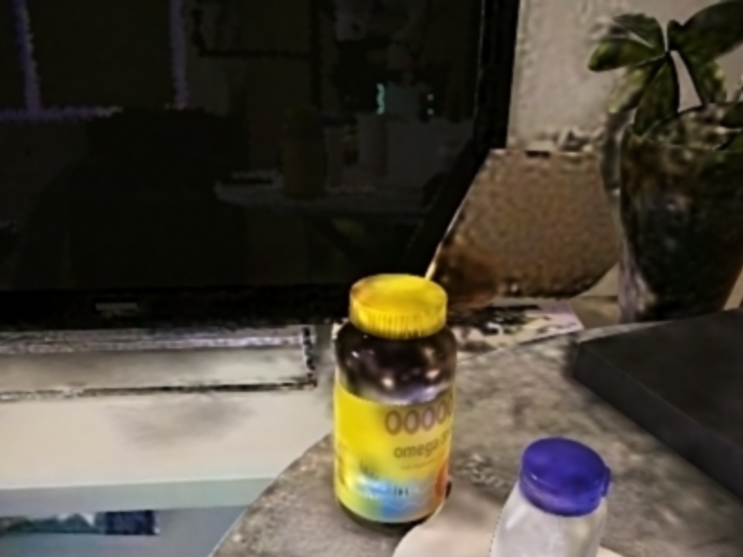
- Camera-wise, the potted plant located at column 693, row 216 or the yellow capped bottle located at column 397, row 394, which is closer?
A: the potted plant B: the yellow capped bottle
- B: the yellow capped bottle
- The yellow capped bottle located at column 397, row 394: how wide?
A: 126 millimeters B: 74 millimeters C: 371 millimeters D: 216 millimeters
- B: 74 millimeters
